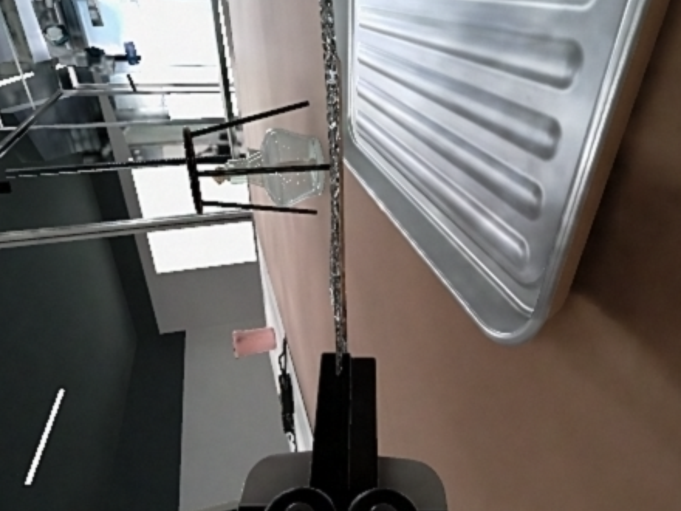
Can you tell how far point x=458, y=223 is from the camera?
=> 0.199 metres
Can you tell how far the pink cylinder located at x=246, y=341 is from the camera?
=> 1.512 metres
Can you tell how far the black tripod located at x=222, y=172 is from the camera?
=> 0.405 metres
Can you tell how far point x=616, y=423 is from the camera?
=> 0.126 metres
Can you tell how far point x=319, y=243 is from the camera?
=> 0.533 metres
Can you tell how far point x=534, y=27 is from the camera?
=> 0.140 metres
